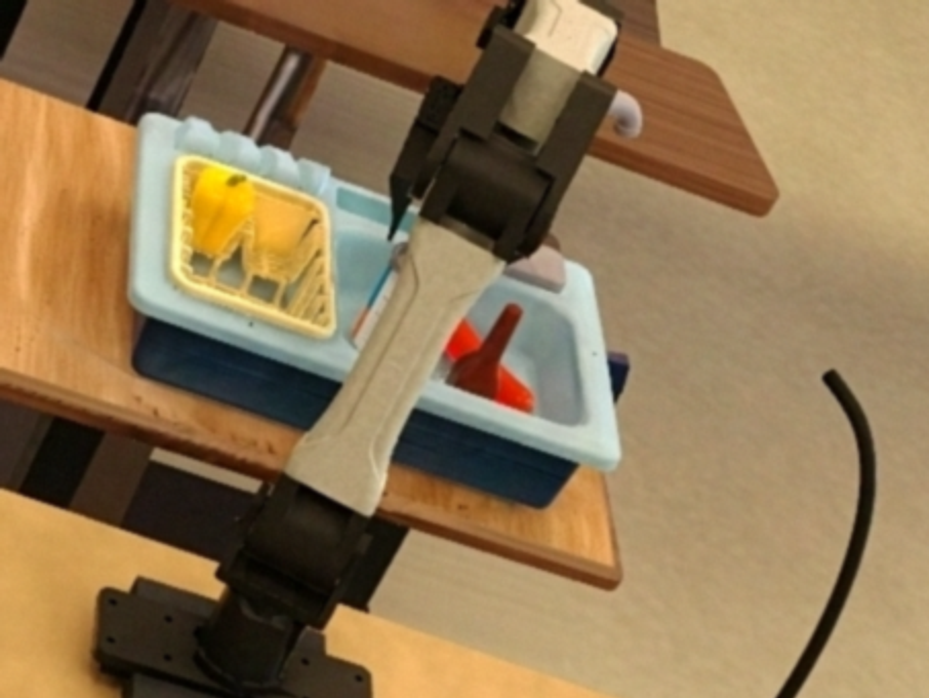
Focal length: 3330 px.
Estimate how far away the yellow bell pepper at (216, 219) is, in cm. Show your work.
Physical span ≈ 6.5 cm
Edges: (207, 252), (231, 172)
Apparent span = sqrt((231 - 207)^2 + (252 - 172)^2) = 84 px
Distance from the camera = focal length * physical span / apparent span = 3330 * 6.5 / 84 = 257.7 cm
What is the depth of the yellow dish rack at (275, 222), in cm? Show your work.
Physical span ≈ 13.1 cm
Edges: (170, 217), (331, 271)
Apparent span = sqrt((331 - 170)^2 + (271 - 217)^2) = 170 px
Distance from the camera = focal length * physical span / apparent span = 3330 * 13.1 / 170 = 256.6 cm
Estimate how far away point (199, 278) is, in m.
2.54
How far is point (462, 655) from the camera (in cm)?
243.7
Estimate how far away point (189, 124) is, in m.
2.59
